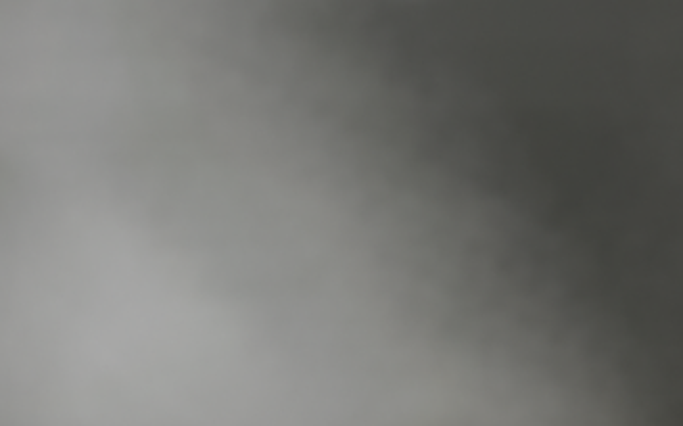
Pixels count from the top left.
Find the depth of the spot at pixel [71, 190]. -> ~69 mm.
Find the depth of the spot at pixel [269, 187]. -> ~69 mm.
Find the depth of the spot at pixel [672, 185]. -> ~69 mm.
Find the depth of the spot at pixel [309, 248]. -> ~73 mm.
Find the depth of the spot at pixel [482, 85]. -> ~63 mm.
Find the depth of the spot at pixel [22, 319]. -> ~79 mm.
